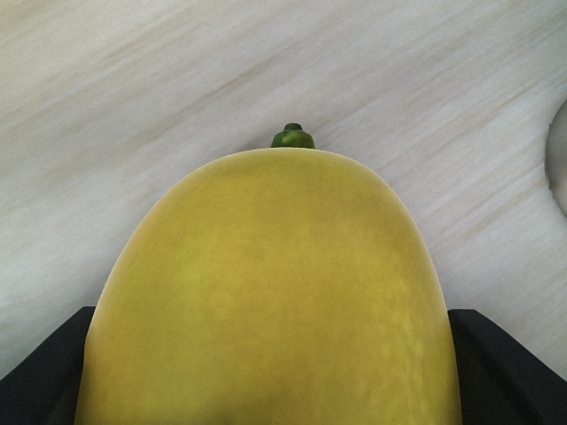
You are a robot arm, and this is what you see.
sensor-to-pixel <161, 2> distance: 16.7 cm
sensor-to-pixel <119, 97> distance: 16.2 cm
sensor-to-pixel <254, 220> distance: 9.4 cm
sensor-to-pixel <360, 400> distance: 8.9 cm
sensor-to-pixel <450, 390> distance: 10.4 cm
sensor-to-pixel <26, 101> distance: 15.9 cm
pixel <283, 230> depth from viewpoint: 9.4 cm
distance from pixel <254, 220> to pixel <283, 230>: 0.4 cm
